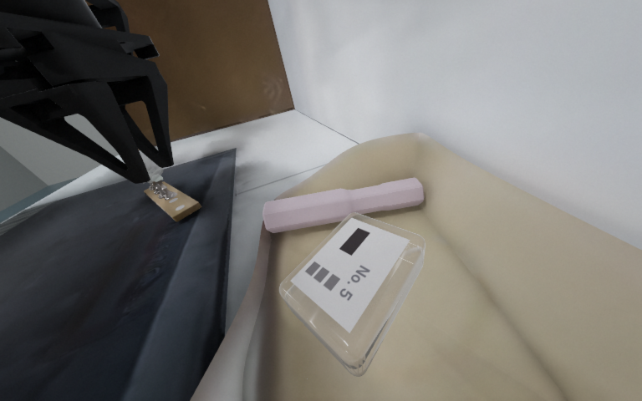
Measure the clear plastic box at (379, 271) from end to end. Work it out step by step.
Physical size ≈ 5.5 cm
Endpoints: (315, 335), (417, 234)
Size in pixels = sqrt((417 - 315)^2 + (335 - 234)^2) = 144 px
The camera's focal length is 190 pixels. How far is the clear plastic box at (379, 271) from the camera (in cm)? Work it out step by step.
Depth = focal length * physical size / size in pixels = 190 * 5.5 / 144 = 7.3 cm
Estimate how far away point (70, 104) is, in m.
0.116
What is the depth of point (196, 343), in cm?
8.8
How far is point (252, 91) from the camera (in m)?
0.506
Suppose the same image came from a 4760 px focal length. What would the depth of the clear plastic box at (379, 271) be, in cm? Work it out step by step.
Depth = focal length * physical size / size in pixels = 4760 * 5.5 / 144 = 181.8 cm
